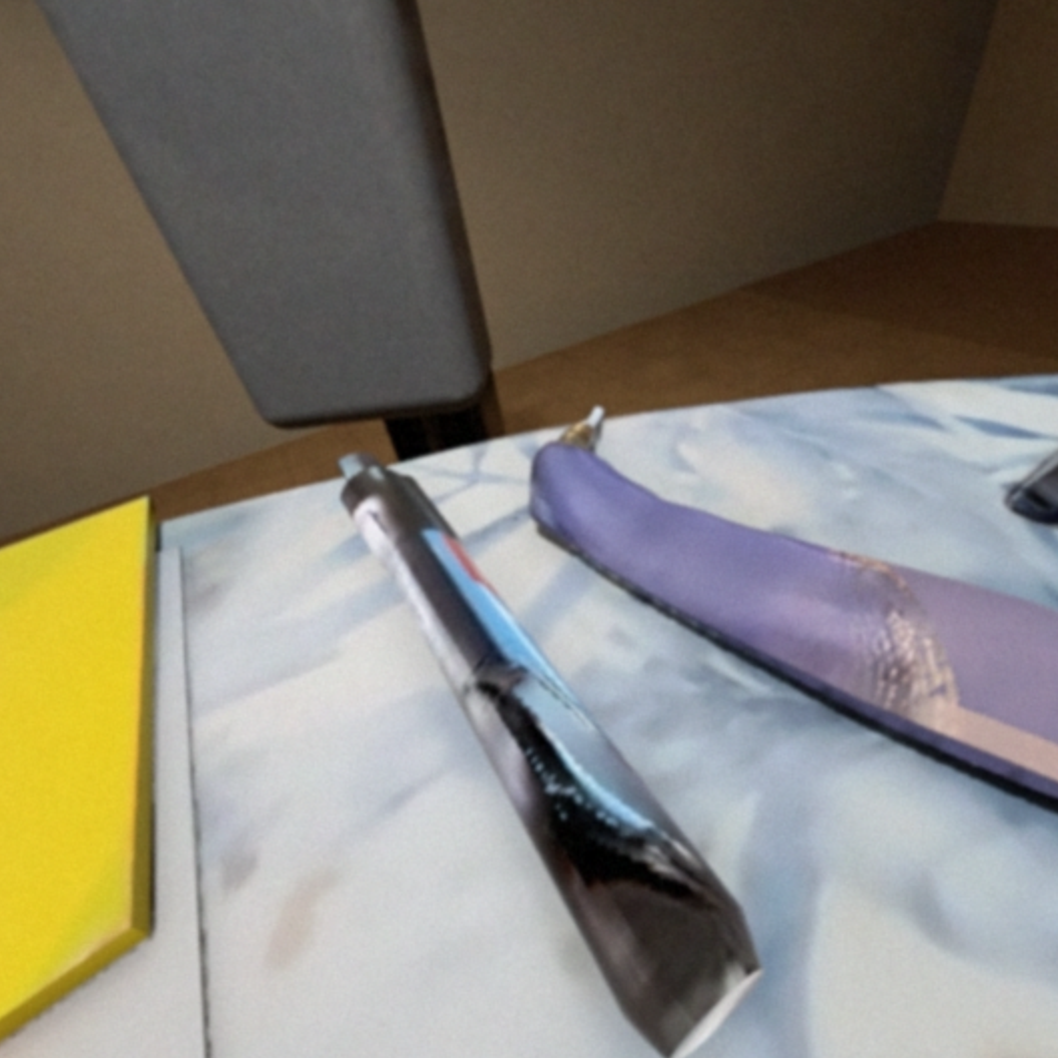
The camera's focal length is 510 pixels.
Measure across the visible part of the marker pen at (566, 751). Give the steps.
Actual size ≈ 12.9 cm
Edge pixels: (426, 493), (717, 1027)
Apparent size = √((717 − 426)² + (1027 − 493)²) = 608 px
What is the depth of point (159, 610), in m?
0.143
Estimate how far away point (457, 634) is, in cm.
10.1
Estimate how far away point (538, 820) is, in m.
0.073
